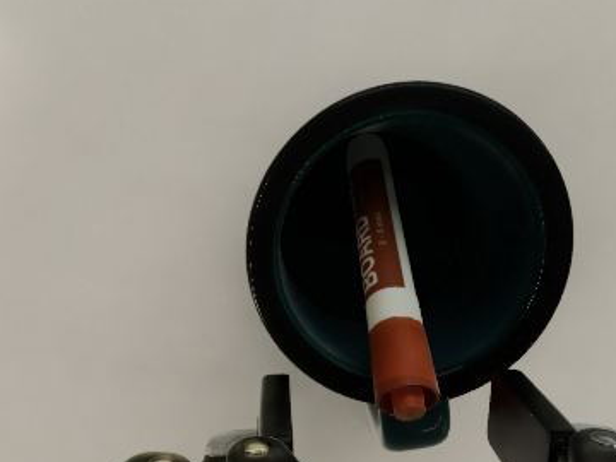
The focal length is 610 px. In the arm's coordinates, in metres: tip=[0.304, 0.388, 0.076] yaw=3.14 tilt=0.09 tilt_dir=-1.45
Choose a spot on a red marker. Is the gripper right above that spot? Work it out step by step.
Red marker: at (377, 267)
Going straight down, the gripper lands at: (373, 370)
Error right in the image: about 0.004 m
Error up in the image: about 0.029 m
Image right, in the arm's axes = (cos(yaw), sin(yaw)) = (cos(3.14), sin(3.14)) = (-1.000, 0.002)
Image up, in the arm's axes = (-sin(yaw), cos(yaw)) = (-0.002, -1.000)
Move = error right * image right + error up * image up = 0.004 * (-1.000, 0.002) + 0.029 * (-0.002, -1.000) = (-0.004, -0.029) m
Target = tip + move = (0.304, 0.388) + (-0.004, -0.029) = (0.300, 0.359) m
Distance to move = sqrt((-0.004)^2 + (-0.029)^2) = 0.029 m
Lined up (within 0.02 m)? 0.029 >= 0.02, so no
